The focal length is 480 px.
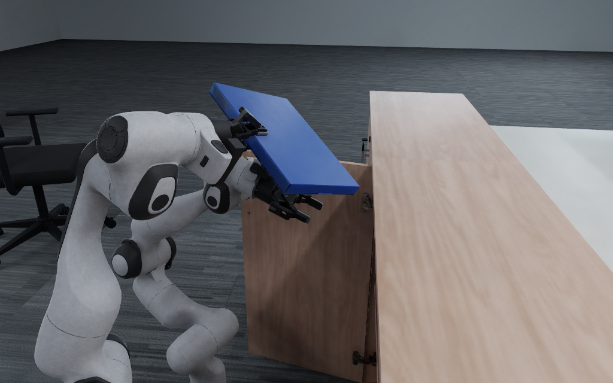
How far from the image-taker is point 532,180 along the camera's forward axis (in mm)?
1219

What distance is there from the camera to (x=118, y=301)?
32.62 inches

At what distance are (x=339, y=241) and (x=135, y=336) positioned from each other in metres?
1.035

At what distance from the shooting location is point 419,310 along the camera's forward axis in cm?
73.8

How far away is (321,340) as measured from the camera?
5.499ft

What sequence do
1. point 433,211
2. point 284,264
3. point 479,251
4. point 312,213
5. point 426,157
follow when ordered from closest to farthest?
1. point 479,251
2. point 433,211
3. point 426,157
4. point 312,213
5. point 284,264

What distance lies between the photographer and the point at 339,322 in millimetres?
1619

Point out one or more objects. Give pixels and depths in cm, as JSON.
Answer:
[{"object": "blue folder", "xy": [284, 154], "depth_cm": 95.7}]

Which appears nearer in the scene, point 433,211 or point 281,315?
point 433,211

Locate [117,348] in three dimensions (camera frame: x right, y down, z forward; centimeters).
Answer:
(-36.6, 30.3, 92.1)

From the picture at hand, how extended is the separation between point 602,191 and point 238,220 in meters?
1.956

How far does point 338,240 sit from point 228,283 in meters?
0.996

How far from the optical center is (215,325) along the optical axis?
4.774 feet

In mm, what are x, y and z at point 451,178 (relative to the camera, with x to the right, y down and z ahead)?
(371, -33, 1226)

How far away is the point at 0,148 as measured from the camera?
2156mm

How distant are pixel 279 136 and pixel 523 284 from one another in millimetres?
543

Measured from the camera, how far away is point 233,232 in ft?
9.104

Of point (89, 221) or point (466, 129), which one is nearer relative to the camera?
point (89, 221)
